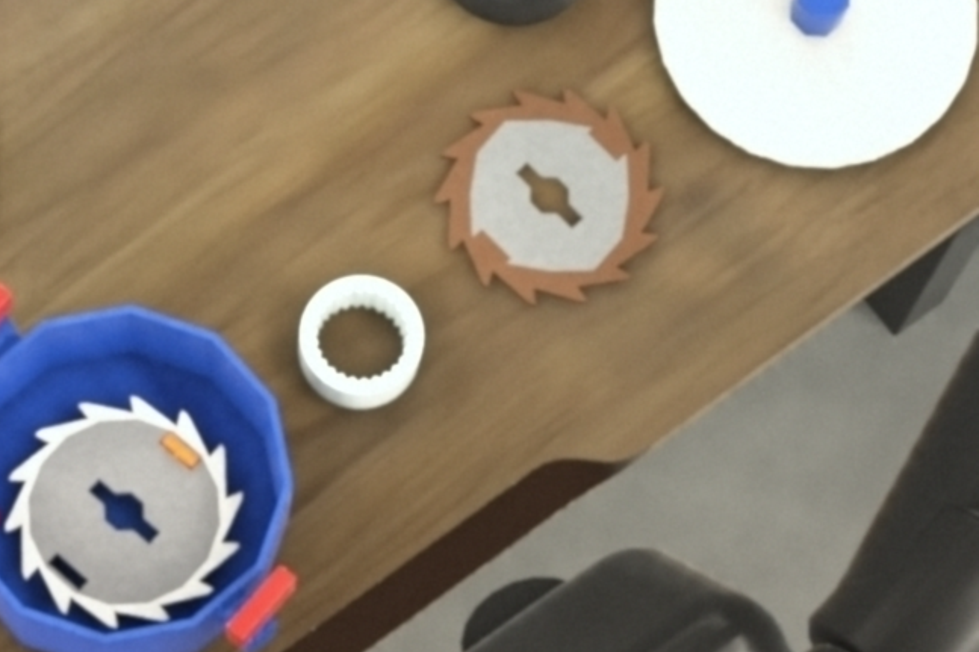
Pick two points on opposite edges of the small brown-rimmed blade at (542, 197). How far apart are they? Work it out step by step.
Actual size ≈ 13.1 cm
Opposite edges: (434, 204), (664, 190)
Size in the image = sqrt((664 - 434)^2 + (204 - 190)^2) = 230 px
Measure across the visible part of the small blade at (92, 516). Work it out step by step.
Actual size ≈ 13.1 cm
Opposite edges: (6, 529), (242, 495)
Size in the image = sqrt((242 - 6)^2 + (529 - 495)^2) = 238 px
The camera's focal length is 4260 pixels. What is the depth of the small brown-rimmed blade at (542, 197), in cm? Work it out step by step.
Distance from the camera = focal length * actual size / size in the image = 4260 * 13.1 / 230 = 242.6 cm
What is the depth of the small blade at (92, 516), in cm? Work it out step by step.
Distance from the camera = focal length * actual size / size in the image = 4260 * 13.1 / 238 = 234.5 cm
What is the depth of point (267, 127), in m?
2.44
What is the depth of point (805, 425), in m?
3.19
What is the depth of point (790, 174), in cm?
243.6
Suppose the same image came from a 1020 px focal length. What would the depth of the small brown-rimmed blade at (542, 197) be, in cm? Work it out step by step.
Distance from the camera = focal length * actual size / size in the image = 1020 * 13.1 / 230 = 58.1 cm
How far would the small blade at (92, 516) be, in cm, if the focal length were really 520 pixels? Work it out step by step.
Distance from the camera = focal length * actual size / size in the image = 520 * 13.1 / 238 = 28.6 cm
